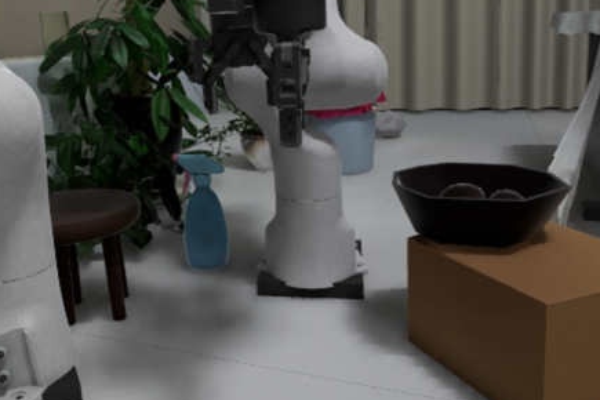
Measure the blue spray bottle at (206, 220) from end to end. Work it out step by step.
Physical size ≈ 15.2 cm
Edge pixels: (206, 186), (206, 268)
Size in the image = 268 - 186 = 82 px
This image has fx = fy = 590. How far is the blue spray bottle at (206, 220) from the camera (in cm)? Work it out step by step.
Depth = focal length · physical size / size in the image = 590 · 15.2 / 82 = 109.4 cm
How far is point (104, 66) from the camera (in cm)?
144.1
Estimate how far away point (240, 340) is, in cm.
83.6
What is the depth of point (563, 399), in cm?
59.9
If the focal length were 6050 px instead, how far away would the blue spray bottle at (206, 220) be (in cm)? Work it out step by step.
Depth = focal length · physical size / size in the image = 6050 · 15.2 / 82 = 1121.5 cm
